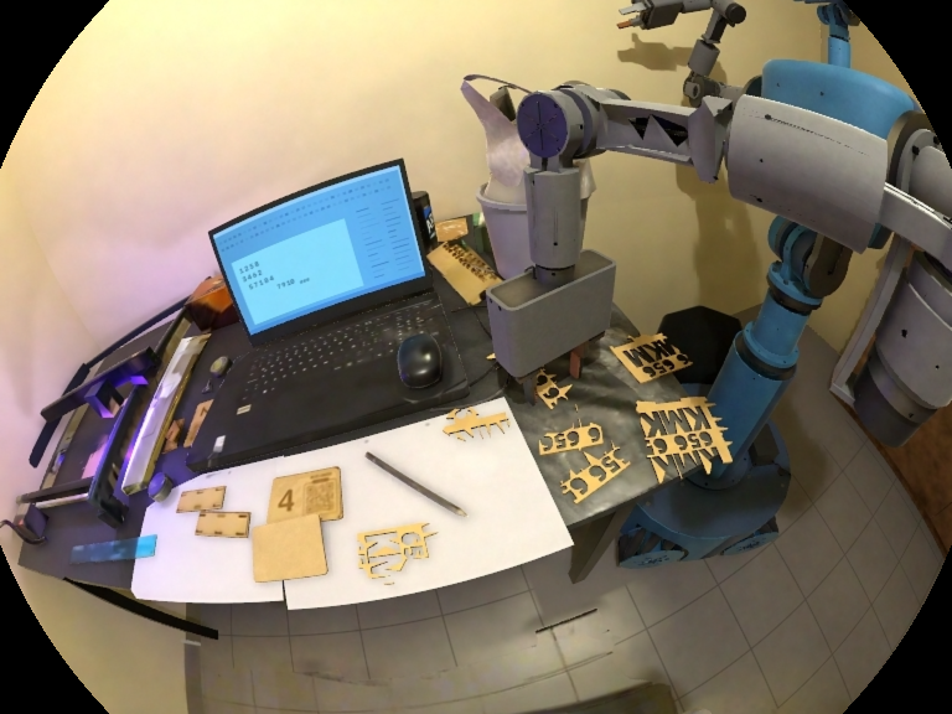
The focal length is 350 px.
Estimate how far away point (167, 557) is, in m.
0.29
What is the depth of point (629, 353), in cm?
45.6
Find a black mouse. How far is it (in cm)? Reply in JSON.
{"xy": [413, 371], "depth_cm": 42.0}
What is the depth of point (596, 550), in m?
0.60
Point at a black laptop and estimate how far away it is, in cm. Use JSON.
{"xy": [299, 254], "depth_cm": 52.5}
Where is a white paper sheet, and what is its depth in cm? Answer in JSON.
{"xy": [187, 575], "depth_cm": 27.4}
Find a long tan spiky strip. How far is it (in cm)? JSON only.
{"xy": [461, 424], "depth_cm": 40.9}
